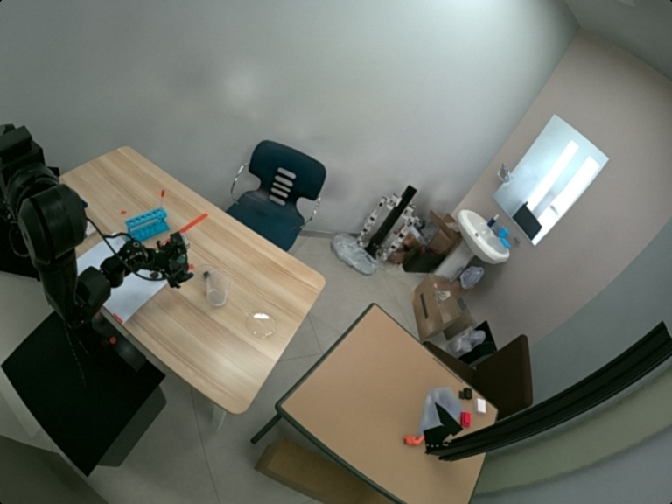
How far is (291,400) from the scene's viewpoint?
692mm

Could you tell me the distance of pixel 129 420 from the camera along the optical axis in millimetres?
617

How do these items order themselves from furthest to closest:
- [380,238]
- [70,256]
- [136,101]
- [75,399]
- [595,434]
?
[380,238]
[136,101]
[595,434]
[75,399]
[70,256]

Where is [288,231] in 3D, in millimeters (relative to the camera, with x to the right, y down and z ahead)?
(-275, -118, 1643)

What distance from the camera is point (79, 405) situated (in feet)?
1.812

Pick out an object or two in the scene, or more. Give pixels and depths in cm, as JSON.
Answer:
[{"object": "blue test tube rack", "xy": [150, 233], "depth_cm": 84.8}, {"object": "empty clear petri dish", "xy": [255, 319], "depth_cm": 83.3}, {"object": "clear plastic beaker", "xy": [214, 278], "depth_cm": 80.6}]

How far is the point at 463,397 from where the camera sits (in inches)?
35.56

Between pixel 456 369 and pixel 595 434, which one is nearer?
pixel 595 434

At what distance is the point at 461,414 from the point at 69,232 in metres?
1.156

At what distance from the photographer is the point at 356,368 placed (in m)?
0.841

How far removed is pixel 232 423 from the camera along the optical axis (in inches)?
46.60

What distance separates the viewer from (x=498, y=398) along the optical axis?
107.1 cm

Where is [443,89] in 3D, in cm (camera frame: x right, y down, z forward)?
(71.8, -108.8, 163.2)

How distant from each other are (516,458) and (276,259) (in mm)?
1588

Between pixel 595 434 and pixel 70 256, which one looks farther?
pixel 595 434

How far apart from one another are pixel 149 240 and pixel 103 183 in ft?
1.332

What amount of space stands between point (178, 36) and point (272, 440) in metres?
2.072

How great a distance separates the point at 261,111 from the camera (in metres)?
1.476
